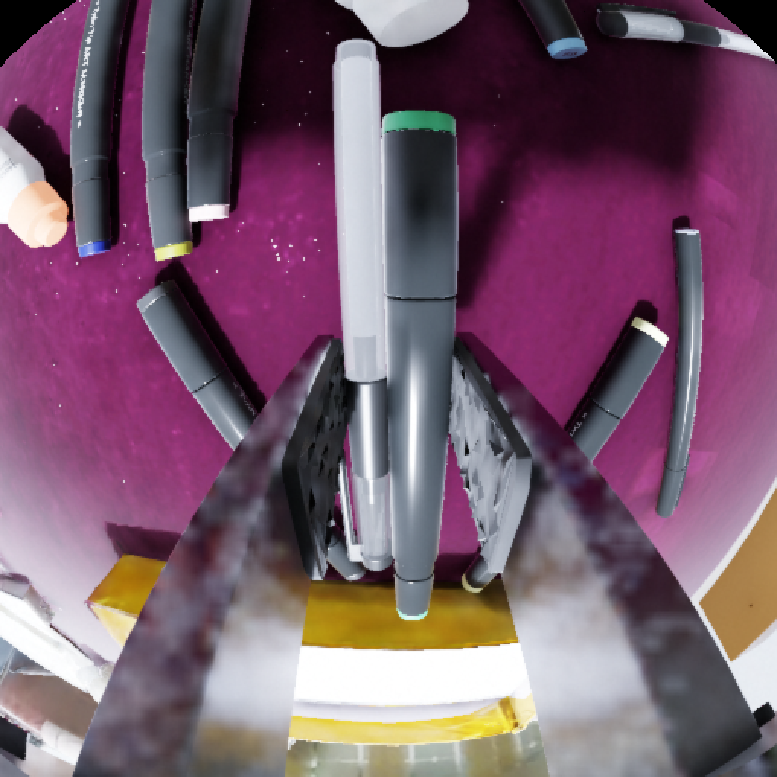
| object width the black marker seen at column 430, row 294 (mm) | 14 |
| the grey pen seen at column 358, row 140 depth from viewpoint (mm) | 54 |
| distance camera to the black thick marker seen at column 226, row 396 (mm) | 116 |
